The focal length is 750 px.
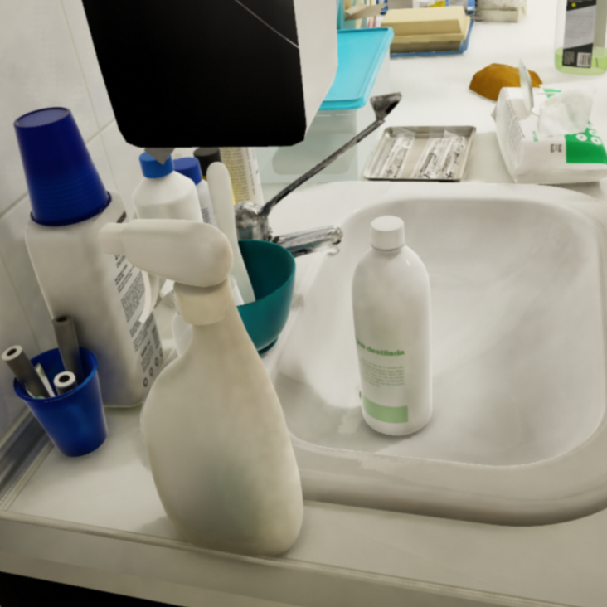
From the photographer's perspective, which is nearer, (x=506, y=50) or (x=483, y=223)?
(x=483, y=223)

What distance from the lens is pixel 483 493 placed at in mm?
581

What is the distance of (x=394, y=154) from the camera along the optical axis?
1123mm

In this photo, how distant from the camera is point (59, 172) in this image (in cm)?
61.6

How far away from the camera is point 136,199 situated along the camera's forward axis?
0.81 m

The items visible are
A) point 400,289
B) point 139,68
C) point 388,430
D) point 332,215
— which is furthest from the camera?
point 332,215

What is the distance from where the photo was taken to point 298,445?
64.8 cm

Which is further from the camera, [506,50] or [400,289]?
[506,50]

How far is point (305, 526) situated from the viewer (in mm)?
599

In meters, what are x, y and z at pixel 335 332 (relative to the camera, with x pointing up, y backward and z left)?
(-0.036, -0.927, -0.039)

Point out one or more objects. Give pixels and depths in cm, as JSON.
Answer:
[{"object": "upturned blue cup", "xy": [44, 131], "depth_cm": 60.0}, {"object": "grey hollow cylinder", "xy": [22, 375], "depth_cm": 65.3}, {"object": "white round bottle", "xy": [384, 370], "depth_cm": 78.0}, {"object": "white spray bottle", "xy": [225, 421], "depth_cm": 49.3}]

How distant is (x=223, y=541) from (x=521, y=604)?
8.58 inches

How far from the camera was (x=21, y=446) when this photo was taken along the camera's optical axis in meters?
0.70

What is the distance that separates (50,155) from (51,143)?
0.01m

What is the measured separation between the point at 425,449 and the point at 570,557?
0.881ft

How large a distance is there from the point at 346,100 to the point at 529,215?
28.4 cm

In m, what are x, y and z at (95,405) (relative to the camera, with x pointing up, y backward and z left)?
(-0.092, -0.678, 0.188)

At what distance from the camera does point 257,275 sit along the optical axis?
79.5 cm
